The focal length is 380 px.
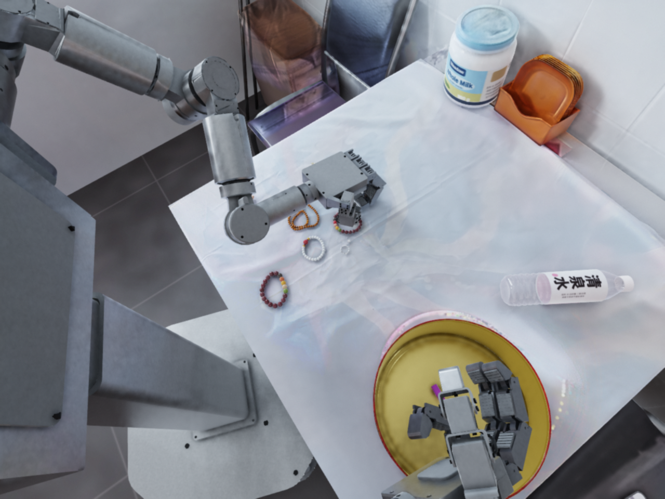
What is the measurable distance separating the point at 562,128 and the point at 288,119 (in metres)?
0.950

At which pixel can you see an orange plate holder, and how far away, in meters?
(509,107), 0.924 meters

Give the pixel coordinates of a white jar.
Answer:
[475, 74]

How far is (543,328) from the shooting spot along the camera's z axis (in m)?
0.718

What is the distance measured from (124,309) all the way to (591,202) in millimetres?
942

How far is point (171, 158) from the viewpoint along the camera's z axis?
6.675 feet

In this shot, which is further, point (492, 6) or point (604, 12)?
point (492, 6)

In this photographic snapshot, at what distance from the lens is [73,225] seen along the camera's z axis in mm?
473

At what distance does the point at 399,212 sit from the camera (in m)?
0.864

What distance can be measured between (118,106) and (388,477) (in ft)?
6.387

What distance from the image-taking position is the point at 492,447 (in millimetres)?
446

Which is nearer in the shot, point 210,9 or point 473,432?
point 473,432

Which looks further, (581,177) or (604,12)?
(581,177)

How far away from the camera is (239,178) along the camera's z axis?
0.660m

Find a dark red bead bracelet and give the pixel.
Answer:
(263, 294)

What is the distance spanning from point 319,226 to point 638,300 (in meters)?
0.654

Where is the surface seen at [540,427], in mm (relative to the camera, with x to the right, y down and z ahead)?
(333, 285, 603)

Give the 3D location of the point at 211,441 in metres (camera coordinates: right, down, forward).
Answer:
(-0.325, 0.515, 1.010)

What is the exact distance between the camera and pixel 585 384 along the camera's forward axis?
0.668m

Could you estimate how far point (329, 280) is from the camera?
0.804 metres

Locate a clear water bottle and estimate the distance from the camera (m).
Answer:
[528, 289], 0.694 m
